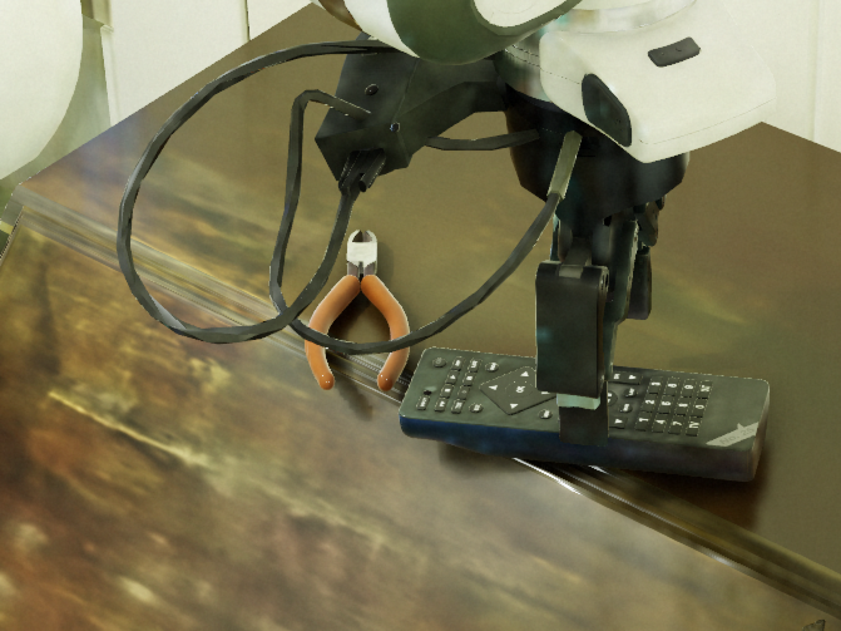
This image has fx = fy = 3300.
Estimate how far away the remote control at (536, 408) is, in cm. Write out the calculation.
Actual size ≈ 16.3 cm
Edge pixels: (406, 395), (765, 431)
Apparent size = √((765 - 406)² + (431 - 395)²) = 361 px
Depth = focal length × actual size / apparent size = 3300 × 16.3 / 361 = 149.0 cm
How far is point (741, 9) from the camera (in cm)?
168.6
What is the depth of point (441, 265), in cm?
159.4
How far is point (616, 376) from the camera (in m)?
1.477
